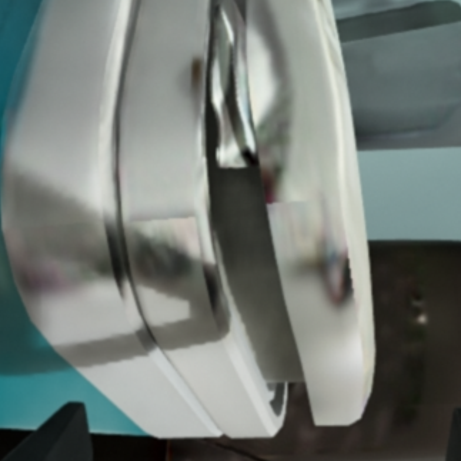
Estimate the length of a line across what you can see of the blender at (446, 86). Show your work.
Real size ≈ 13.1 cm
Opposite edges: (437, 26), (456, 146)
Size in the image = √((456 − 437)² + (146 − 26)²) = 121 px
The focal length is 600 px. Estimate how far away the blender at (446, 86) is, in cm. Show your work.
Distance from the camera = focal length × real size / size in the image = 600 × 13.1 / 121 = 65.0 cm
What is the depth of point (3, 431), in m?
0.36
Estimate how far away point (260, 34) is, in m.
0.14
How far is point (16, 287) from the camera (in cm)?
13.8
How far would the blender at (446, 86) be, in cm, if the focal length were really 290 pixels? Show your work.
Distance from the camera = focal length × real size / size in the image = 290 × 13.1 / 121 = 31.4 cm
